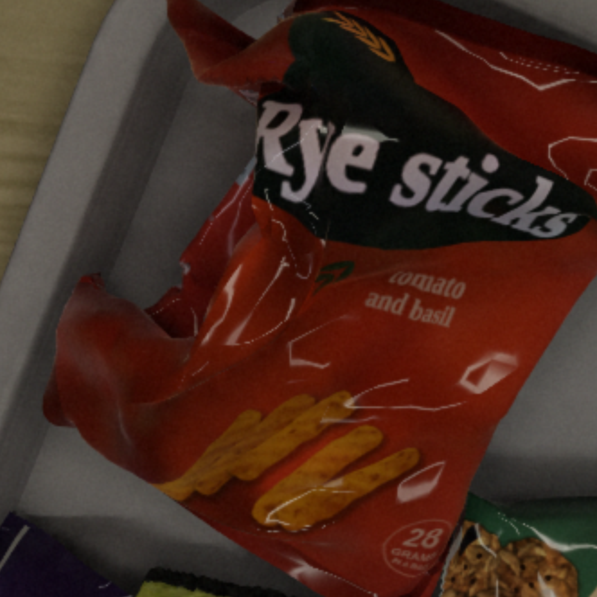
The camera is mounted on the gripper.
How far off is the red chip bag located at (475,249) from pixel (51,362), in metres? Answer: 0.114
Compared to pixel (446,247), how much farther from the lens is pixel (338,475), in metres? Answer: 0.028
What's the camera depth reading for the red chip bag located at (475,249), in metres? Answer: 0.172
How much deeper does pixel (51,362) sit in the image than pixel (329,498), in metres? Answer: 0.033
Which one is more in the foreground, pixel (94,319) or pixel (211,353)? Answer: pixel (211,353)
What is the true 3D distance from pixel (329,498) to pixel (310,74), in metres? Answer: 0.097
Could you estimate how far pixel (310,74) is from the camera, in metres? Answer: 0.139
